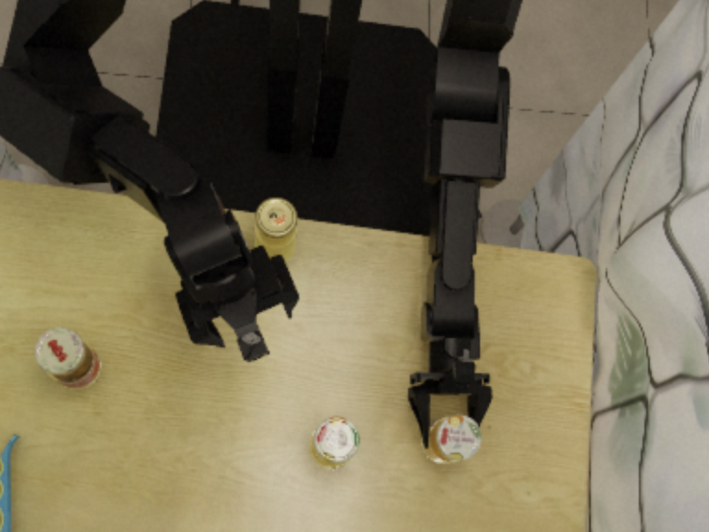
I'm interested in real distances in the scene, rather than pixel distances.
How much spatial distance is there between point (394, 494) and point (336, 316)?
10.53 inches

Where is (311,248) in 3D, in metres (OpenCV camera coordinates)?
(-0.064, -0.026, 1.341)

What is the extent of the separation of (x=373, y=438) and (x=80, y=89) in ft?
1.97

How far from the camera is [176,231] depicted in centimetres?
91.7

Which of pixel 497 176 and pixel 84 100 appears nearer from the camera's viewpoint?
pixel 84 100

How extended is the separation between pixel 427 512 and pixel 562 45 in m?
1.52

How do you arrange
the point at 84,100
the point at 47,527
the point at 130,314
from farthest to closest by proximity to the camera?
the point at 130,314 → the point at 47,527 → the point at 84,100

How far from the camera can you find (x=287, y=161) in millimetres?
1931

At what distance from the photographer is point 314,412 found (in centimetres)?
127.1

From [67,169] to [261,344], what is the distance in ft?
0.96

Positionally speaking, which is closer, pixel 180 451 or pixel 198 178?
pixel 198 178

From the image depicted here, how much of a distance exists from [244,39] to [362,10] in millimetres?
444

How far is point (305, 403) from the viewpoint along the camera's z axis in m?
1.27

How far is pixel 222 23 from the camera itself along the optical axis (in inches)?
79.18

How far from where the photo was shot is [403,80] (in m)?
2.02

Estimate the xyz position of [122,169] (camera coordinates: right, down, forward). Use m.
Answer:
(-0.245, -0.102, 0.977)

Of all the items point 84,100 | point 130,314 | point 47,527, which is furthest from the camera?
point 130,314

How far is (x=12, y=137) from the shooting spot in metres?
1.05

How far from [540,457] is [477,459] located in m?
0.09

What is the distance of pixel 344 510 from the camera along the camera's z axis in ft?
4.06

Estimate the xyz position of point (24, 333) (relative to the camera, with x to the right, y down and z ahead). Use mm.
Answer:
(-452, 94, 1265)

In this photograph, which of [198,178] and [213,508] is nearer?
[198,178]

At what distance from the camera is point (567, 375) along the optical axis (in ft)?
4.34
